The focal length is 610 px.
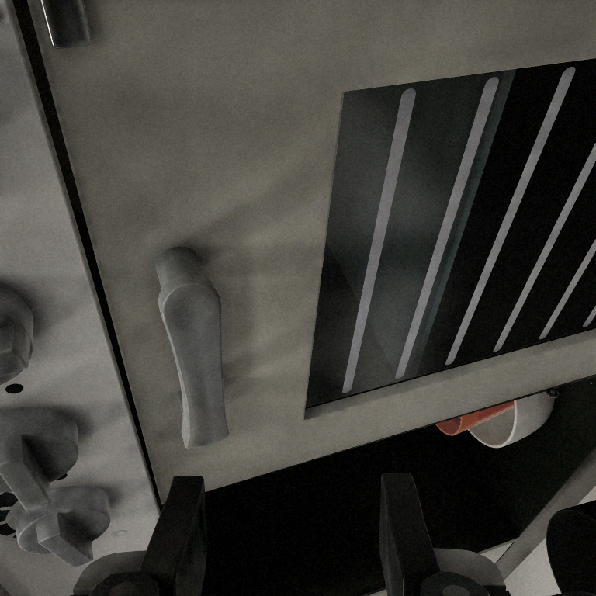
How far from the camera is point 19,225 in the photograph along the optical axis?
0.567 feet

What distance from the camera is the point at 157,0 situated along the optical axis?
0.144m

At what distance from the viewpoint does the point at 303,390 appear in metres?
0.298

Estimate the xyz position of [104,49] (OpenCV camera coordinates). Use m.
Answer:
(-0.047, -0.060, 0.148)

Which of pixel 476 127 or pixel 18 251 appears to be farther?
pixel 476 127

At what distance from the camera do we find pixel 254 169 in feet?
0.623

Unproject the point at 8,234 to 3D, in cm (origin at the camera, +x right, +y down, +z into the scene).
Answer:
(-8.2, -1.8, 17.4)

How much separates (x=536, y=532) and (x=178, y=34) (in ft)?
2.325

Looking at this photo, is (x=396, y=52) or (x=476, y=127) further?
(x=476, y=127)

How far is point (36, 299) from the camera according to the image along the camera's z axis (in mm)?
195

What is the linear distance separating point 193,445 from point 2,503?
9.8 centimetres

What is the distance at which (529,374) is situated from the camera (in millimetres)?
375

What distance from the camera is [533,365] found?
0.368m

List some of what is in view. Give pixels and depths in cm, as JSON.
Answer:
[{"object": "stove knob", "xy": [29, 452], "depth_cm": 23.0}]

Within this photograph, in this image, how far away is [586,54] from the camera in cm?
20.1

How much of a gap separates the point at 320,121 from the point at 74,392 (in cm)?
13.8

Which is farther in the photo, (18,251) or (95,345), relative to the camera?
(95,345)

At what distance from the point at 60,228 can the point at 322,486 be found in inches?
21.33
